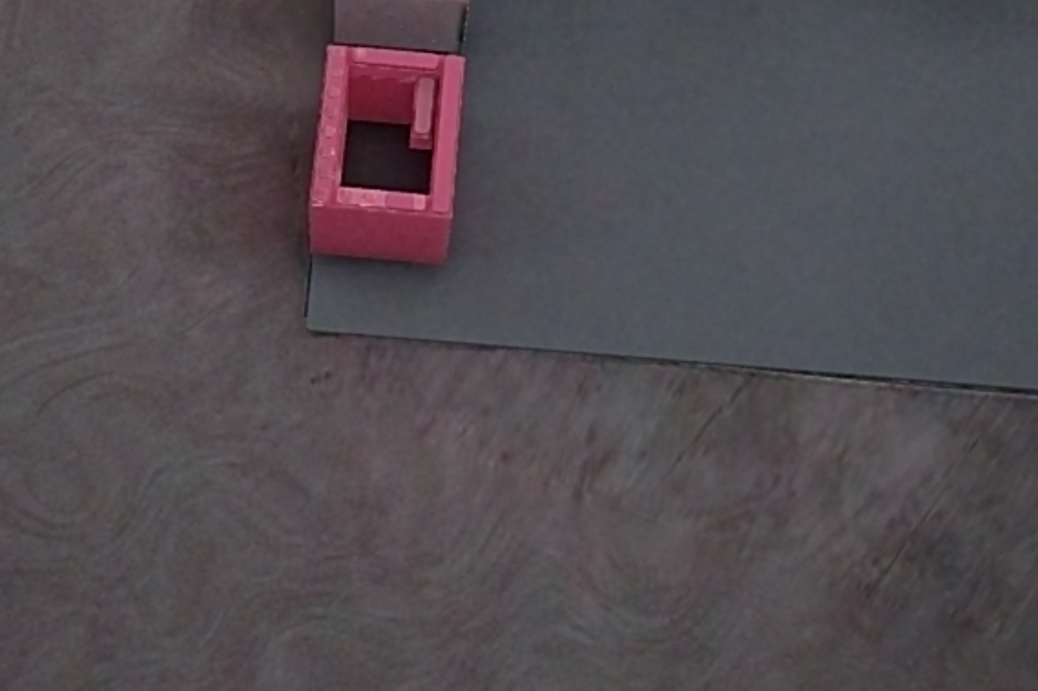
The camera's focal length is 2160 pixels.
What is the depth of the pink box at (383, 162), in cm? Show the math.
True span ≈ 7.6 cm
Edge pixels: (376, 258), (393, 49)
Span in the image = √((393 − 376)² + (258 − 49)²) = 210 px
Depth = focal length × true span ÷ span in the image = 2160 × 7.6 ÷ 210 = 78.2 cm
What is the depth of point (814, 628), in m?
0.735
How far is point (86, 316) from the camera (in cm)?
77.2
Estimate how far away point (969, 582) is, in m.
0.743
